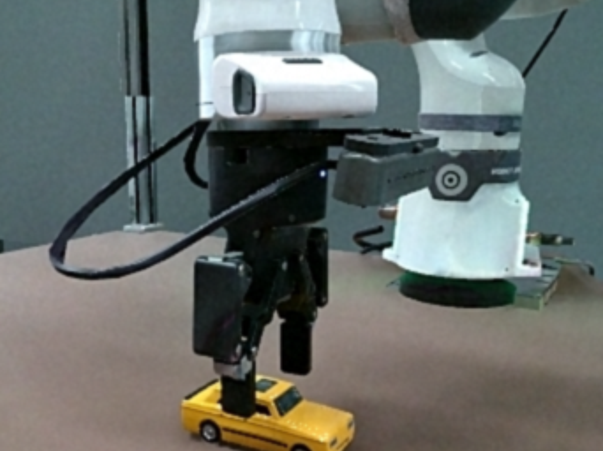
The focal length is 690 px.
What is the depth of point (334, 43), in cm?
39.0
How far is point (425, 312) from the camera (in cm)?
76.6
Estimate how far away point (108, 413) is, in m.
0.51
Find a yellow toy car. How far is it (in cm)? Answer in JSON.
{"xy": [293, 421], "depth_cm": 43.2}
